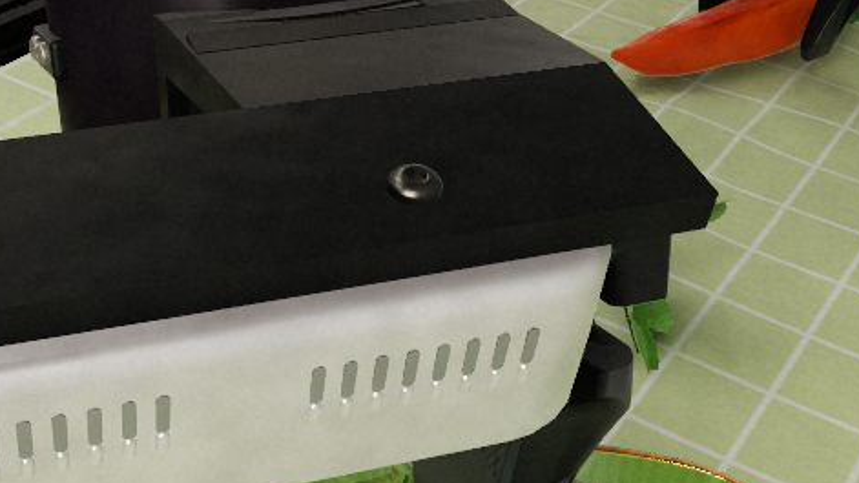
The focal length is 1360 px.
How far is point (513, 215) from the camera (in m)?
0.134
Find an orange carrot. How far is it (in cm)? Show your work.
Pixel: (730, 31)
Opposite edges: (718, 5), (742, 61)
Size in pixels = √((742 - 718)² + (61 - 5)²) = 61 px
Physical size ≈ 3.3 cm
Distance from the camera = focal length × physical size / size in pixels = 1360 × 3.3 / 61 = 73.6 cm
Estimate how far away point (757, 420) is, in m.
0.504
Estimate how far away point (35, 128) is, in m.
0.631
